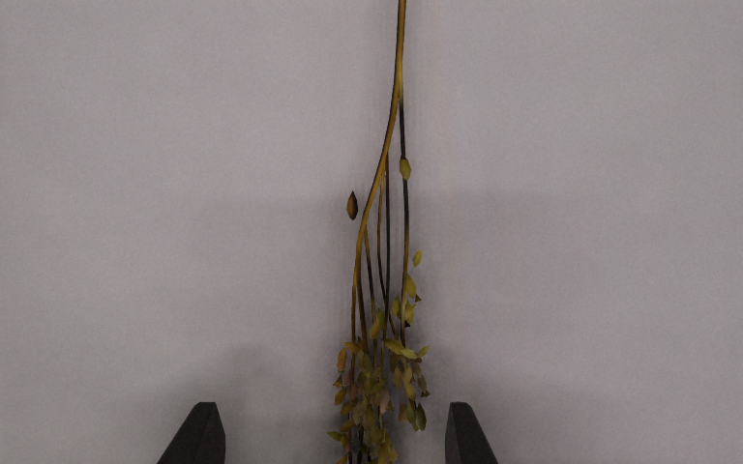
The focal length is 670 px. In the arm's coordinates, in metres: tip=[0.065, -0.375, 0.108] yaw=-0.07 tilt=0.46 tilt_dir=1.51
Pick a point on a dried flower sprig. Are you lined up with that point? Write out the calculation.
Dried flower sprig: at (367, 377)
Spot straight below the gripper: (339, 367)
Error right in the picture ≈ 0.005 m
Error up in the picture ≈ -0.001 m
Picture right, in the arm's axes = (cos(yaw), sin(yaw)) = (cos(-0.07), sin(-0.07)) = (0.998, -0.070)
Picture up, in the arm's axes = (-sin(yaw), cos(yaw)) = (0.070, 0.998)
Move = error right × picture right + error up × picture up = 0.005 × (0.998, -0.070) + (-0.001) × (0.070, 0.998) = (0.005, -0.001) m
Goal = tip + move = (0.065, -0.375) + (0.005, -0.001) = (0.070, -0.376) m
Length of the move = √(0.005² + (-0.001)²) = 0.005 m
Lined up (within 0.02 m)? 0.005 < 0.02, so yes
